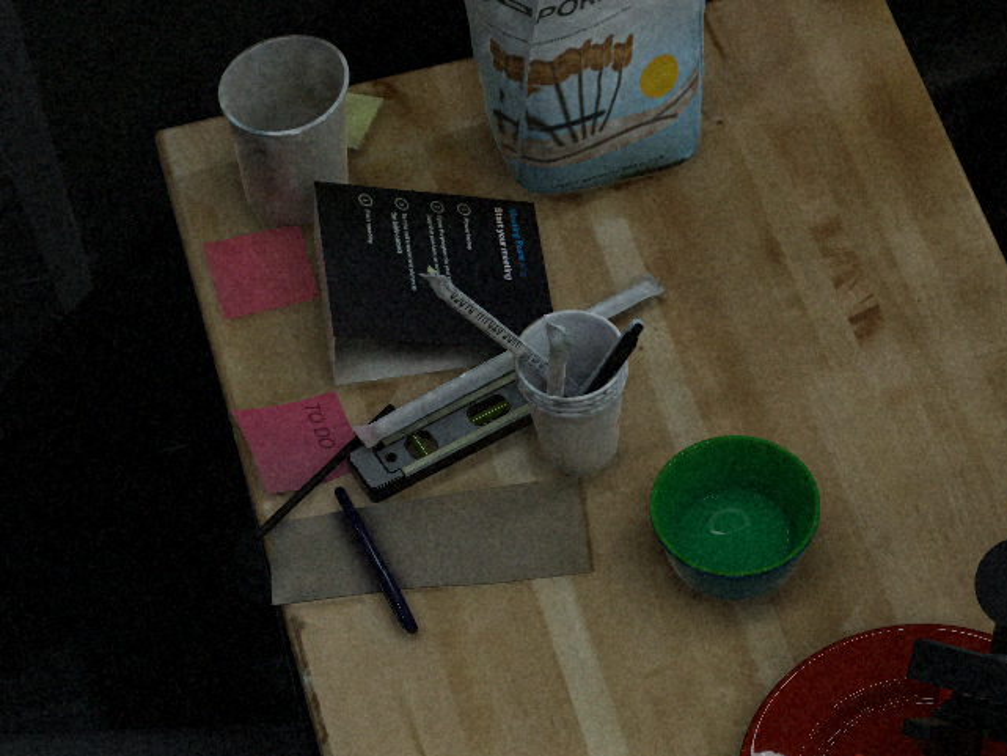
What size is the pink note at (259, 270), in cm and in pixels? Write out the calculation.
Real span ≈ 7.4 cm
Edges: (213, 282), (308, 259)
Span in pixels = sqrt((308 - 213)^2 + (282 - 259)^2) = 98 px
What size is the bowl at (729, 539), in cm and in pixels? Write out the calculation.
Real span ≈ 11.9 cm
Edges: (694, 589), (768, 440)
Span in pixels = sqrt((768 - 694)^2 + (589 - 440)^2) = 166 px
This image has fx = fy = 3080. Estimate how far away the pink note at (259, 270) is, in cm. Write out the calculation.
Distance = focal length * real span / span in pixels = 3080 * 7.4 / 98 = 232.6 cm
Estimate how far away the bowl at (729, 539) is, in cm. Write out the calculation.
Distance = focal length * real span / span in pixels = 3080 * 11.9 / 166 = 220.8 cm
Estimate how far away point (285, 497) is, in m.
2.231
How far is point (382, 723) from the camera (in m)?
2.124
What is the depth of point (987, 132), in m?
3.594
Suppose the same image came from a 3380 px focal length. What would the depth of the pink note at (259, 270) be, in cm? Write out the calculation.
Distance = focal length * real span / span in pixels = 3380 * 7.4 / 98 = 255.2 cm
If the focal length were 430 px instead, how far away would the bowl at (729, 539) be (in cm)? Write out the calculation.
Distance = focal length * real span / span in pixels = 430 * 11.9 / 166 = 30.8 cm
